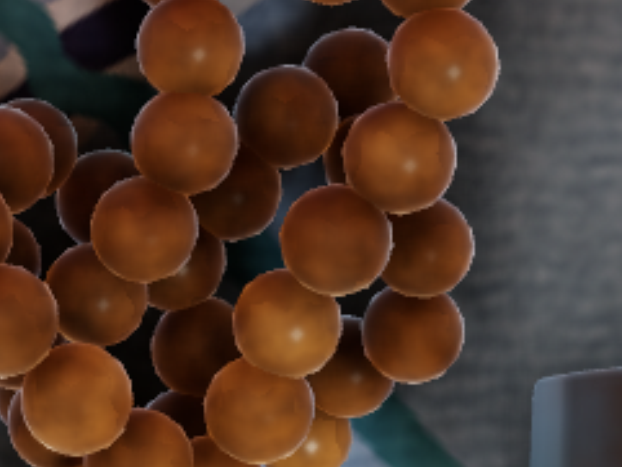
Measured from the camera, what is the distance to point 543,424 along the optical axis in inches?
7.47

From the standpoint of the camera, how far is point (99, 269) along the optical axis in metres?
0.179

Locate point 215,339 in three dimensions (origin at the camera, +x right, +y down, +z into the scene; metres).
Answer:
(-0.007, 0.008, 0.185)

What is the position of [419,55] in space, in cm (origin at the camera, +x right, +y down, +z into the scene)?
(0.8, -1.3, 16.8)

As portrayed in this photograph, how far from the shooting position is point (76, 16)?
188 mm

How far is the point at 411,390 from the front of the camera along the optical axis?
0.653ft

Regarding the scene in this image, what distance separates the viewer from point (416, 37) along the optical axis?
16.9 centimetres

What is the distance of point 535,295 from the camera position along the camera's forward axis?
0.201m

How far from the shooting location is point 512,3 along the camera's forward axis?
191 millimetres

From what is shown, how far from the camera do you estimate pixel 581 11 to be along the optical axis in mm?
192

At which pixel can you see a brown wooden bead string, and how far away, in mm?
[207, 447], 178 mm
